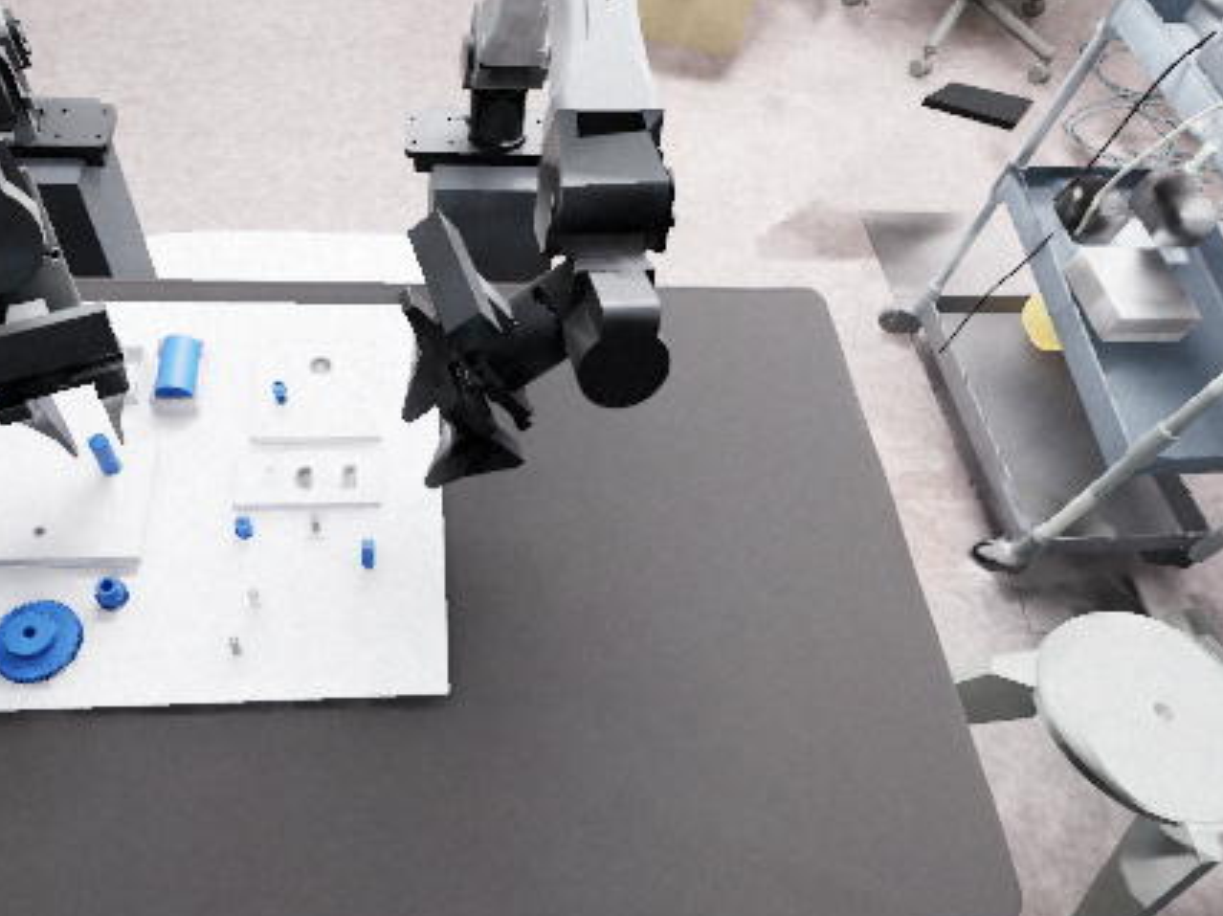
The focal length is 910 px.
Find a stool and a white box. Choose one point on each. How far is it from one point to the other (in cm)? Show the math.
Stool: at (1215, 765), depth ≈ 104.2 cm
White box: at (1155, 300), depth ≈ 144.4 cm
Offset across the image ≈ 65.9 cm
Depth offset = 144.4 − 104.2 = 40.2 cm
Total distance = √(offset across the image² + depth offset²) = √(65.9² + 40.2²) = 77.2 cm
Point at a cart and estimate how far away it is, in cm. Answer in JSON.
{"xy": [1072, 475], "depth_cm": 172.3}
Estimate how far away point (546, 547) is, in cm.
74.2
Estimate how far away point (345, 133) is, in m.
2.17
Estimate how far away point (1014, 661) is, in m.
1.11
